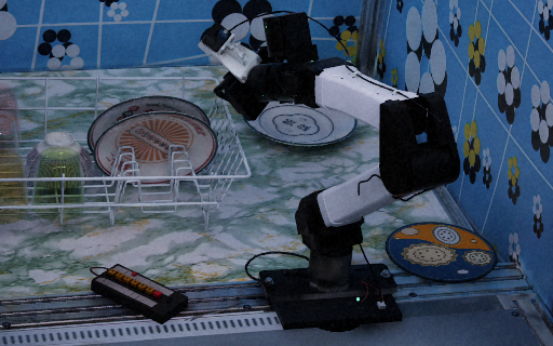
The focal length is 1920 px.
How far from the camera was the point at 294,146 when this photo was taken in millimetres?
3246

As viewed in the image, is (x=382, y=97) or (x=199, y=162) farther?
(x=199, y=162)

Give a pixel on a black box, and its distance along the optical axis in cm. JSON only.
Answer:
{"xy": [112, 279], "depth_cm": 279.4}

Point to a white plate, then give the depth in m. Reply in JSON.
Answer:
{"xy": [133, 129], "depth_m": 2.985}

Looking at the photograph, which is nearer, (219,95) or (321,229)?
(321,229)

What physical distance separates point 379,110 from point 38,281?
0.602 metres

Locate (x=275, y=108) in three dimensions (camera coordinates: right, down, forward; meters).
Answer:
(-0.001, -0.112, 3.337)

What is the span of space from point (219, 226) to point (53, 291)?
0.321 metres

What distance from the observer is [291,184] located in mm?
3135

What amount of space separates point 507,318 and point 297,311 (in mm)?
317

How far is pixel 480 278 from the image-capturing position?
293.5cm

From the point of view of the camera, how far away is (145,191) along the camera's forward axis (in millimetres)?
3072

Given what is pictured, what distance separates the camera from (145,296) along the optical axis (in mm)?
2780

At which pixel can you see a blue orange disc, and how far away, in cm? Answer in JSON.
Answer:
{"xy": [452, 253], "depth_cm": 298.6}

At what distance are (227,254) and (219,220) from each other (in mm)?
100

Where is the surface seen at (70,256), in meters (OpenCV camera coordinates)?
(-0.310, 0.126, 2.888)

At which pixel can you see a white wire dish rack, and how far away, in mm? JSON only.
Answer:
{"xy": [212, 177], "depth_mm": 2899}

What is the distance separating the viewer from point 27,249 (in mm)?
2896

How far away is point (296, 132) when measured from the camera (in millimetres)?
3274

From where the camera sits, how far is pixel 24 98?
130.17 inches
